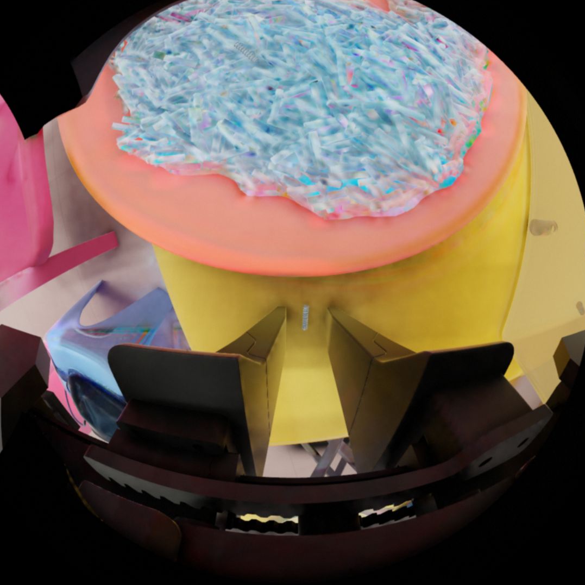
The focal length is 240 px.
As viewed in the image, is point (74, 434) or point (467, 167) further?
point (467, 167)

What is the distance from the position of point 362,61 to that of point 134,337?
1.982 ft

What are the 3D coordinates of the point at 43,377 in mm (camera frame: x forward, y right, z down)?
(27, -47, 17)

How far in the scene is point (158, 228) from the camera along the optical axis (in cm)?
7.0

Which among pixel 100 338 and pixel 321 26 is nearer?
pixel 321 26

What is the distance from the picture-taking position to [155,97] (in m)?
0.06

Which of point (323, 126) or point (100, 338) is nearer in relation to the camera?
point (323, 126)

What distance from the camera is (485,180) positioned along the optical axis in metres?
0.06

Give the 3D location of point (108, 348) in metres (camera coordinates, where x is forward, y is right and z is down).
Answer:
(0.405, -0.387, 0.123)

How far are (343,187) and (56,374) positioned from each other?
1.00 metres

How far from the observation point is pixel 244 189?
0.251ft

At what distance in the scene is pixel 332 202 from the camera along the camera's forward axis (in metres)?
0.07

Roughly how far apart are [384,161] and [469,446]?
78mm

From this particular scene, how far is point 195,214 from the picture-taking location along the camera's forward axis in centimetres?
7.5

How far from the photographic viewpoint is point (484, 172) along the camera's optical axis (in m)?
0.06

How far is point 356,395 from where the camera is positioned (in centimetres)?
7.1

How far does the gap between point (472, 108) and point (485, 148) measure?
0.02m
